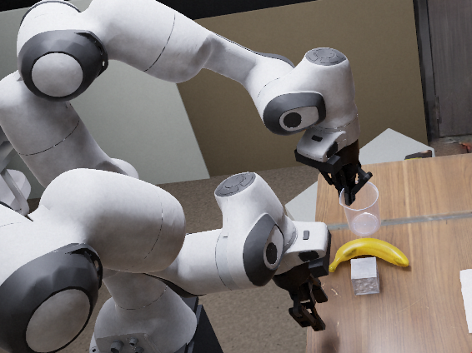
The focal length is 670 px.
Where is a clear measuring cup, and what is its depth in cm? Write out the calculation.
Pixel: (369, 209)
Edge pixels: (345, 215), (379, 205)
Size in the image = sqrt((379 - 345)**2 + (215 - 205)**2) = 35 px
Actual size ~ 7.0 cm
Depth = focal length * actual size / size in the image = 670 * 7.0 / 35 = 134.0 cm
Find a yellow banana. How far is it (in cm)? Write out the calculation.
Pixel: (349, 251)
Edge pixels: (335, 256), (401, 250)
Size in the image = sqrt((401 - 335)**2 + (256 - 250)**2) = 66 px
Actual size ~ 14.2 cm
Depth = focal length * actual size / size in the image = 670 * 14.2 / 66 = 144.2 cm
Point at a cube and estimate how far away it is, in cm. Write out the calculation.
Pixel: (364, 281)
Edge pixels: (363, 258), (366, 294)
Size in the image = sqrt((366 - 363)**2 + (294 - 258)**2) = 36 px
Actual size ~ 7.4 cm
Depth = focal length * actual size / size in the image = 670 * 7.4 / 36 = 137.7 cm
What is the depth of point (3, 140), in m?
2.60
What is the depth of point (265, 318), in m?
2.48
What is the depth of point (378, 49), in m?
2.77
